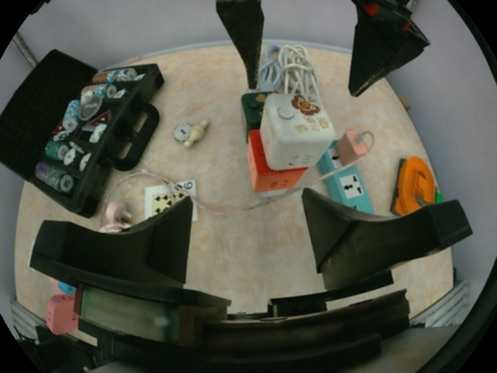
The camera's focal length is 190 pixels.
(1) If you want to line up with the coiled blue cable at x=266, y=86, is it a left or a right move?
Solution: With the gripper as reference, the coiled blue cable at x=266, y=86 sits to the right.
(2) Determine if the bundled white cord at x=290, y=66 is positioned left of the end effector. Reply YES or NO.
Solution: NO
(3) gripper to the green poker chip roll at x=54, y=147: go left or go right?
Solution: The lateral correction needed for the green poker chip roll at x=54, y=147 is to the left.
